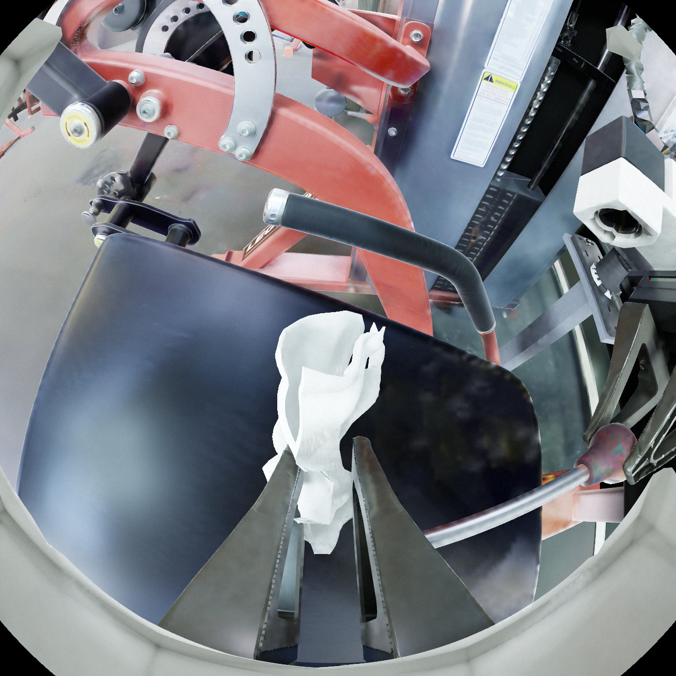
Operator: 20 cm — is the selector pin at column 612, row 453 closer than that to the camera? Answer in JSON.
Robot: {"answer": true}
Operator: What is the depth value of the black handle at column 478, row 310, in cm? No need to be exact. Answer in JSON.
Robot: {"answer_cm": 37}
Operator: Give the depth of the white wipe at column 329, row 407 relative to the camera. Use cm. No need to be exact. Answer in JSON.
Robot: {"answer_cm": 6}
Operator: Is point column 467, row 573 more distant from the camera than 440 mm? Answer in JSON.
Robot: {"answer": false}
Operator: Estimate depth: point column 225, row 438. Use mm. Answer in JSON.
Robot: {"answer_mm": 189}
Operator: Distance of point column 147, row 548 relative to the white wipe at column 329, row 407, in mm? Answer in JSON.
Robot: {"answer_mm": 194}
